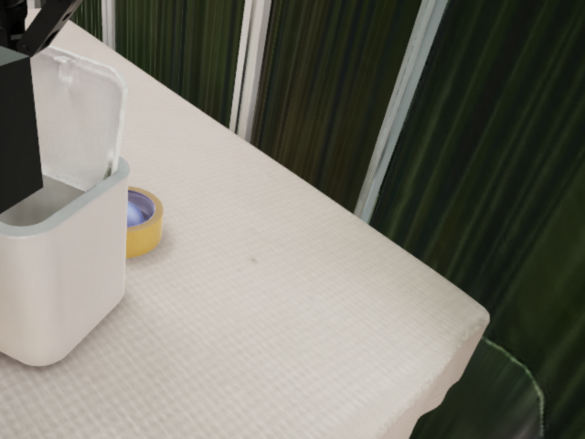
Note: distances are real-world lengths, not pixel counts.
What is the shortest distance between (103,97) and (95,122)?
0.080 feet

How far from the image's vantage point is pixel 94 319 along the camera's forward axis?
0.51 metres

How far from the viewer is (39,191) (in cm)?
53.9

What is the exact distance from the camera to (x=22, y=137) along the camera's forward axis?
87 millimetres

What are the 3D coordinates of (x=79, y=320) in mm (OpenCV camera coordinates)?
(-198, 93, 478)

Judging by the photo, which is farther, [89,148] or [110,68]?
[89,148]

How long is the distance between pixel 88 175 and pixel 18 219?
0.442 feet

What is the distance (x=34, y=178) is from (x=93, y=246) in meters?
0.38

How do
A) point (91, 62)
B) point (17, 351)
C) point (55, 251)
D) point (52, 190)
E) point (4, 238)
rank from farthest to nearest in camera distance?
point (52, 190)
point (17, 351)
point (91, 62)
point (55, 251)
point (4, 238)

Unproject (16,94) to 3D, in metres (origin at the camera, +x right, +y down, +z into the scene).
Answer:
(-0.044, -0.020, 0.082)

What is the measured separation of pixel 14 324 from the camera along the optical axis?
434 millimetres

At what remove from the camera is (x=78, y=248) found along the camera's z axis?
43.0 cm

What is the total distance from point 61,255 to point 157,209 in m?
0.23

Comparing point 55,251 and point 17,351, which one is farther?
point 17,351

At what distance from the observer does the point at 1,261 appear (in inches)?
15.31

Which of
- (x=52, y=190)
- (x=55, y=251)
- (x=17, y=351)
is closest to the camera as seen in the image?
(x=55, y=251)

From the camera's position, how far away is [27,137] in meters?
0.09

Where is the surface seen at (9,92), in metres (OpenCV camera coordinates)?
(-0.044, -0.020, 0.081)

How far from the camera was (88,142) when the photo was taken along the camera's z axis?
46.1cm

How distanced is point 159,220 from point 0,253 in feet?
0.80

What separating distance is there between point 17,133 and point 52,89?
1.368 feet

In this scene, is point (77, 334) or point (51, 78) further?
point (77, 334)

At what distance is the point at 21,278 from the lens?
0.40 m
